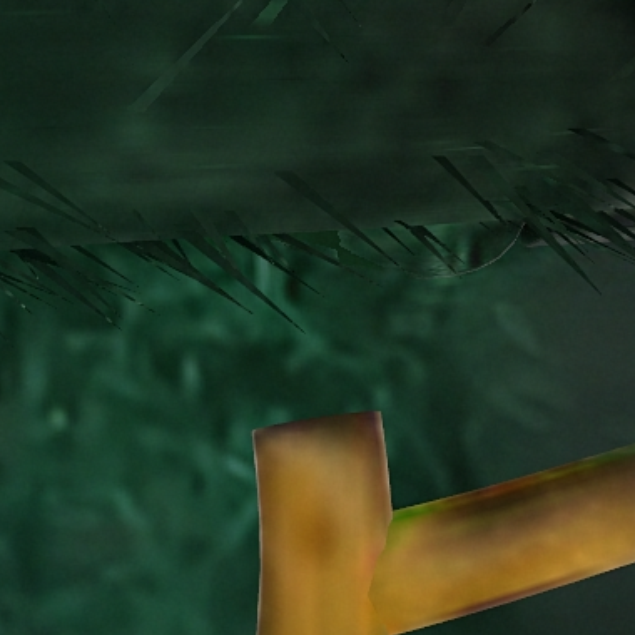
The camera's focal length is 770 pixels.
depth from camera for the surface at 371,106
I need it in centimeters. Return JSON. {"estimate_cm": 9.7}
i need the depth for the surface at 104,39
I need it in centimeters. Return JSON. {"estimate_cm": 8.8}
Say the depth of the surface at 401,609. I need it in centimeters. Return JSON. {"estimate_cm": 10.3}
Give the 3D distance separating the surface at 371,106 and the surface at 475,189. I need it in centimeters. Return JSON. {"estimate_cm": 1.9}
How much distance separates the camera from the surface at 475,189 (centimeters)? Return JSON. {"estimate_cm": 10.6}
